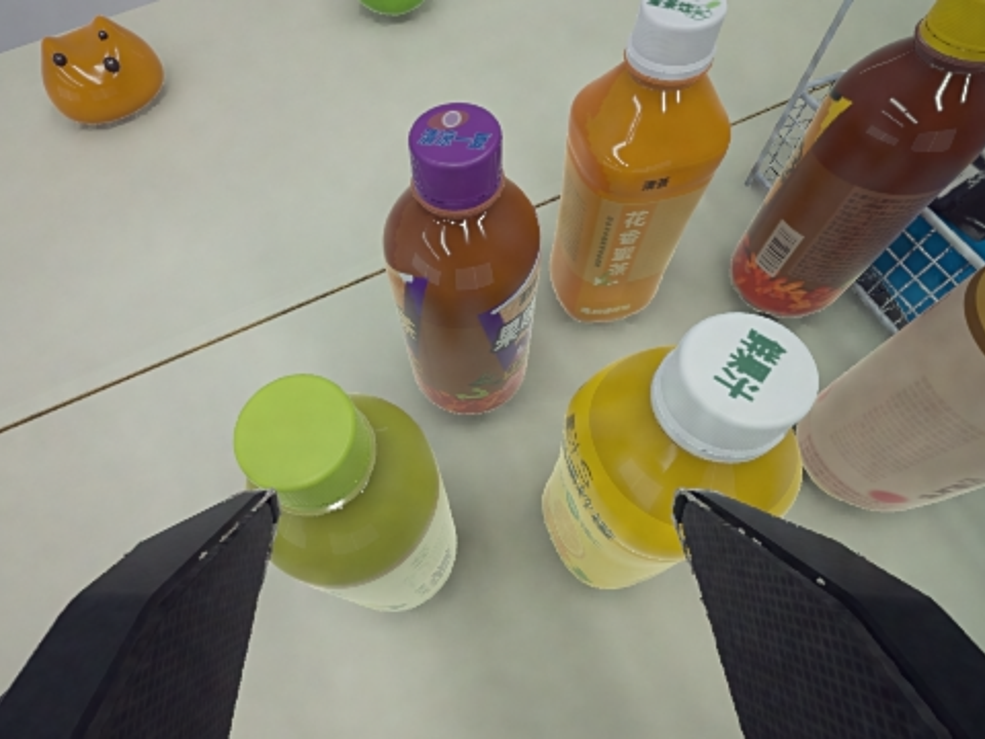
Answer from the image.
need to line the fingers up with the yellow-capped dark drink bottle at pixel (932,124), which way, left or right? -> Right.
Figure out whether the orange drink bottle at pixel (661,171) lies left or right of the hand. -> Right.
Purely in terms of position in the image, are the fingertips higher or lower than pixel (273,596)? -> Higher.
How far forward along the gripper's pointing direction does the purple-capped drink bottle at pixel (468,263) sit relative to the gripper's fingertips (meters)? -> 0.117 m.
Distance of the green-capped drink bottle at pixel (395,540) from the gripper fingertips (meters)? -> 0.076 m.
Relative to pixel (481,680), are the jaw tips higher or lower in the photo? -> Higher.
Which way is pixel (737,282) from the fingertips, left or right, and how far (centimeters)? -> Right 16.3 cm.
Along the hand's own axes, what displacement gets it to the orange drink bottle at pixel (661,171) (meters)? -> Right 0.080 m, up 0.018 m, forward 0.159 m.
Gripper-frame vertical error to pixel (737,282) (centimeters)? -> Down 5.3 cm.
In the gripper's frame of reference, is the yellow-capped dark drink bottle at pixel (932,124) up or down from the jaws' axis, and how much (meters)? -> Up 0.035 m.
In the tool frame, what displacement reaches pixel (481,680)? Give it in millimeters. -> Right 14 mm, down 183 mm, forward 82 mm.
